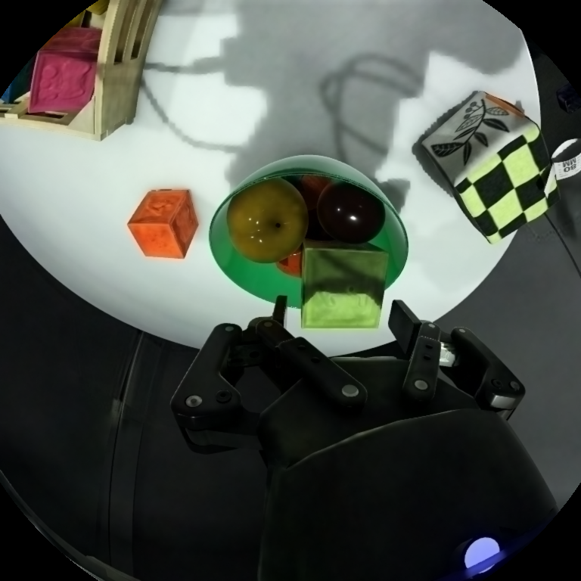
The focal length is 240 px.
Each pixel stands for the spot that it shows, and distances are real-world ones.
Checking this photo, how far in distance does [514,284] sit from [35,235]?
1.731 m

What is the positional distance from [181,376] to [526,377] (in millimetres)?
1455

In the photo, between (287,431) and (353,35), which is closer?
(287,431)

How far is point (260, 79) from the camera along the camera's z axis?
13.0 cm

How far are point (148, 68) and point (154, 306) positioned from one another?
0.491 metres

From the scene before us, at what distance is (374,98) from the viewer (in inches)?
5.21

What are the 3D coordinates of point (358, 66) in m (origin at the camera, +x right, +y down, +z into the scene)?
(0.048, -0.159, 0.113)

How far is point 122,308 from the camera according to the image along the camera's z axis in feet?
1.812

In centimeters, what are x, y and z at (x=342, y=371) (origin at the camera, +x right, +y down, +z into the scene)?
(1.8, 2.8, 7.9)

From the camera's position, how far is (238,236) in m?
0.149

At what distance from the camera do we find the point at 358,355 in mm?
1209

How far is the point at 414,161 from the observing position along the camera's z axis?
0.563 feet

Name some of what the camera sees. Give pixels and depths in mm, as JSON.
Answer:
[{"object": "yellow sphere", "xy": [263, 220], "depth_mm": 140}, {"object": "olive green block", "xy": [341, 269], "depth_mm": 146}, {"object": "orange block", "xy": [162, 232], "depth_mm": 210}]

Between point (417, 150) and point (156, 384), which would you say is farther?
point (156, 384)

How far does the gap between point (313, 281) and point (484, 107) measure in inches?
7.11

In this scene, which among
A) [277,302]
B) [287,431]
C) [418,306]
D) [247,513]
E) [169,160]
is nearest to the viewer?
[287,431]

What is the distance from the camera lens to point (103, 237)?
0.991 feet

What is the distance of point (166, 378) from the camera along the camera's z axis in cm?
78.2
